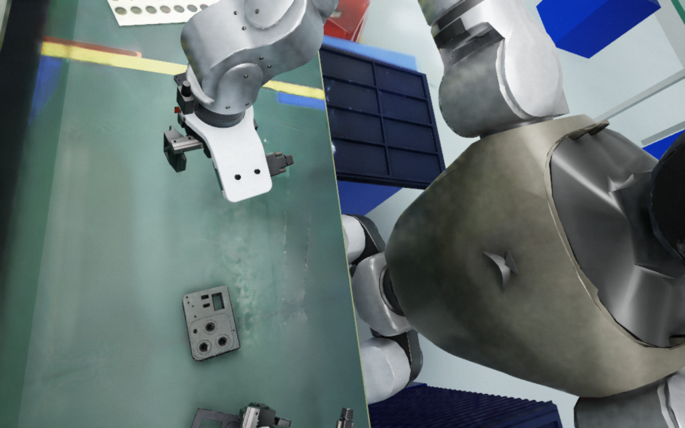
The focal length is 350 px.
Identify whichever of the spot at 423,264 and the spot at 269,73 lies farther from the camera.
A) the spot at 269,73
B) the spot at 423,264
B
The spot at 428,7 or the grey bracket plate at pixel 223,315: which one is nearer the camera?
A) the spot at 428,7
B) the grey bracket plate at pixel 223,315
A
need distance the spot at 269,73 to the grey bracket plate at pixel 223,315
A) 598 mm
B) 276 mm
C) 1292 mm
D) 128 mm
B
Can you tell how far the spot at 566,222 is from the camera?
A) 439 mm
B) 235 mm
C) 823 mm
B
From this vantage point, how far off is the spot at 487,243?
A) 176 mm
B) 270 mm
B
